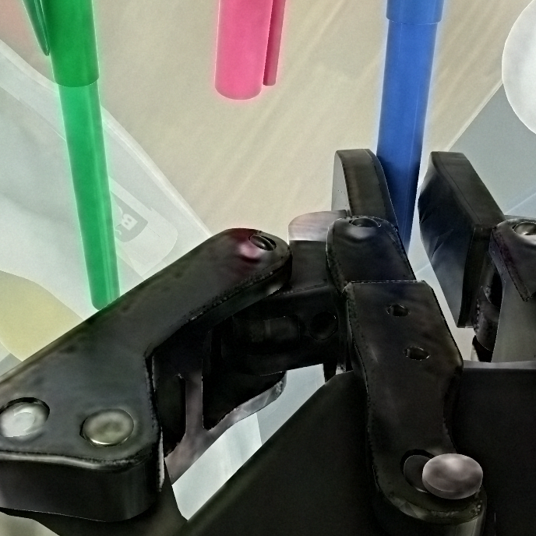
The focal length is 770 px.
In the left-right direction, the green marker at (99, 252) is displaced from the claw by 0.072 metres left.
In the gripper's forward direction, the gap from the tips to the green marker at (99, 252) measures 0.026 metres.
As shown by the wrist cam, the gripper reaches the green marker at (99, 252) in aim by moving down.
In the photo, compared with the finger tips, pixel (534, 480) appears lower.
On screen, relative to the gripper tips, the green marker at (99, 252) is lower.
